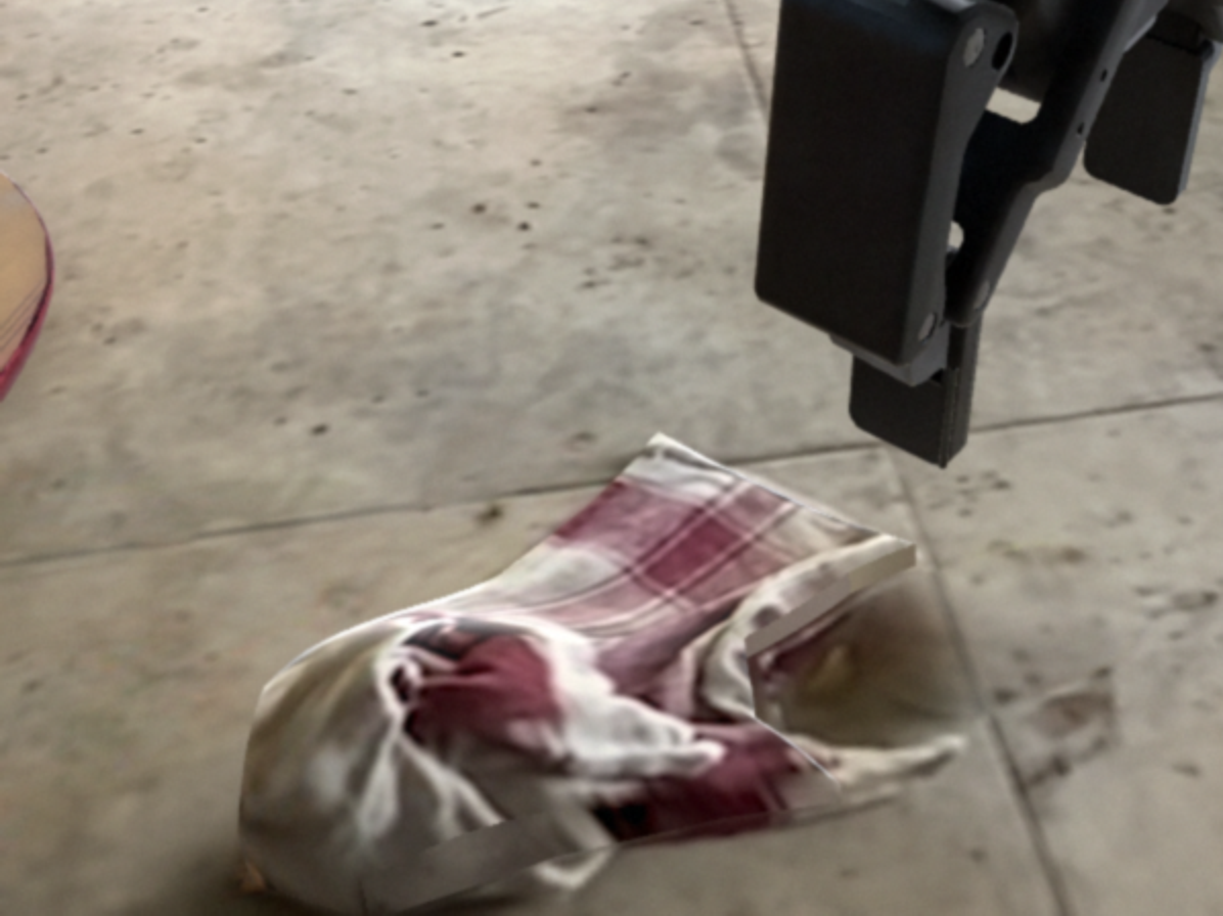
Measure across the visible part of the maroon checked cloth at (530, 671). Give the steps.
Real size ≈ 25.0 cm
Edge pixels: (247, 743), (862, 588)
Size in pixels = √((862 - 247)² + (743 - 588)²) = 634 px
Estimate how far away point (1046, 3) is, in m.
0.27
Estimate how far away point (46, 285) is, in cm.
96.3
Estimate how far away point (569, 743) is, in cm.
64.6
